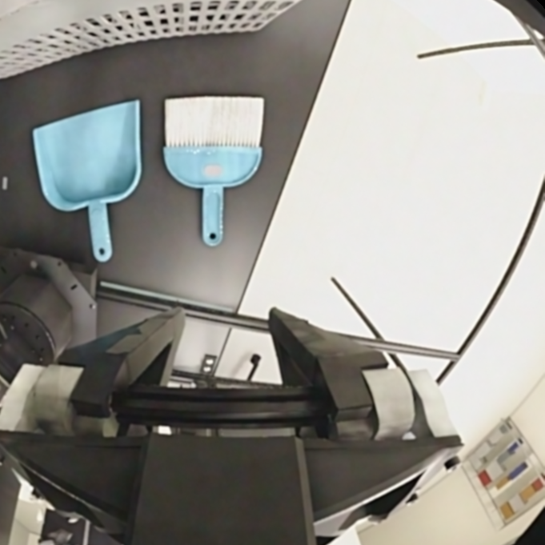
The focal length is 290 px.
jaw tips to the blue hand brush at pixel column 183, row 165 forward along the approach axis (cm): 25.2
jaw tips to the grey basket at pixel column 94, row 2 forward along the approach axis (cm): 8.0
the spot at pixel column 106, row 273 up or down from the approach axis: down
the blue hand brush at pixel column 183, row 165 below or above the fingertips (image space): above
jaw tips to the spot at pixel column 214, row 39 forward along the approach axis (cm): 26.7
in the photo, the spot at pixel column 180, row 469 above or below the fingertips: below
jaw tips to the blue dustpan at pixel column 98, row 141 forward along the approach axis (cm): 24.6
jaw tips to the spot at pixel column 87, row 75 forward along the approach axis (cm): 24.9
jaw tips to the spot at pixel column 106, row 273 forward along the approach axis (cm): 24.4
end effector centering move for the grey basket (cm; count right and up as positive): -9.9, 21.5
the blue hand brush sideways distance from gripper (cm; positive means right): -6.1
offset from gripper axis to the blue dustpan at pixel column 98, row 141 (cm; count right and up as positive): -17.6, 10.0
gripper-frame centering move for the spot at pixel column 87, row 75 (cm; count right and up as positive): -18.9, 19.8
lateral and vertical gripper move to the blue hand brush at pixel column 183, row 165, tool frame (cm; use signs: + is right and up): -6.1, 5.4
